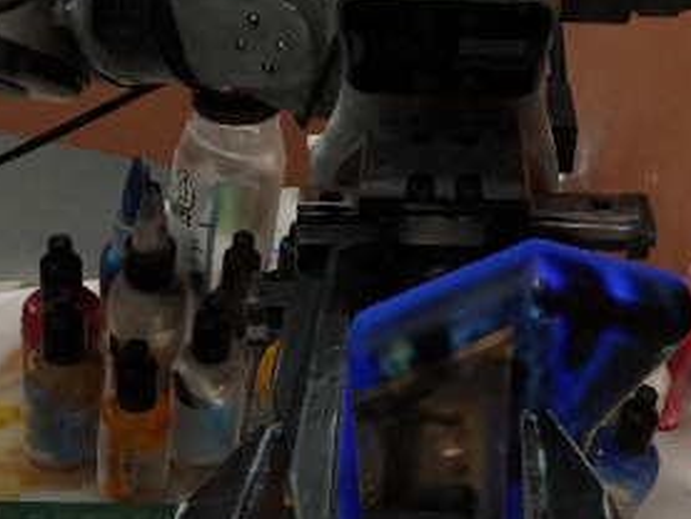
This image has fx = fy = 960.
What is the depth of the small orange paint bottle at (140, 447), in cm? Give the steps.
Physical size: about 2.8 cm
Opposite edges: (97, 447), (169, 447)
Size in the image = 169 - 97 = 72 px
Distance from the camera = focal length * physical size / size in the image = 960 * 2.8 / 72 = 37.3 cm
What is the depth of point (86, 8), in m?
0.344
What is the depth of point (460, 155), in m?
0.209
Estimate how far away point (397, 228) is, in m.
0.206
